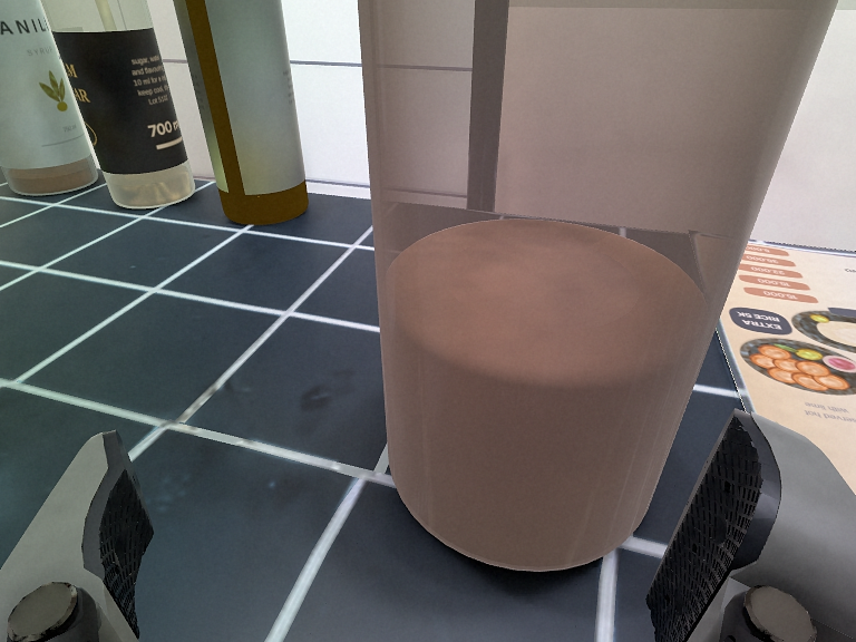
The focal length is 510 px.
which way to nudge the arm for the syrup bottle at column 119, row 129, left or right
left
What's the approach distance from the fingertips to the amber syrup bottle at column 243, row 81 in mm? Leave out the unit.
301
would 110 mm of forward travel leave the gripper short of the spot at pixel column 739, row 328
True or false?
true
Is the spot at pixel column 739, row 328 located at the right of the gripper, in this picture? True or false?
true
How far ahead of the fingertips, in the direction they point, is the syrup bottle at column 119, row 129 in mm? Leave out the unit.
334
how far till the fingertips are even with the spot at pixel column 842, row 464
Use mm. Leave out the unit.
52
Is the amber syrup bottle at column 243, row 81 leftwards compared to the claw? True or false?
true
